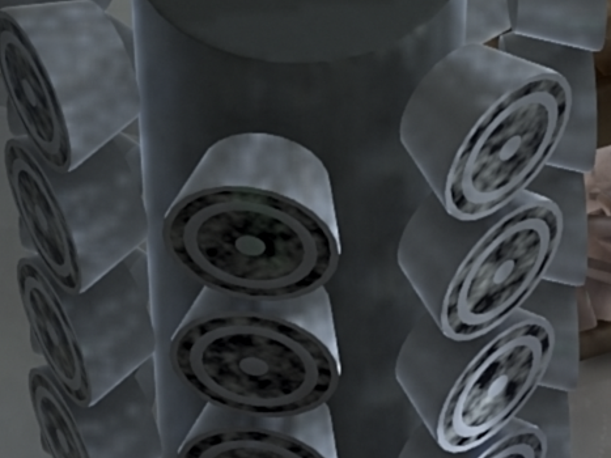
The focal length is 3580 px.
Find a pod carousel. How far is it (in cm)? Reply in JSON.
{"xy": [296, 13], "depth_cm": 108.6}
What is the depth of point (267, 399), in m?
1.127
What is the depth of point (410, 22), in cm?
108.5
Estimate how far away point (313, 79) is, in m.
1.078
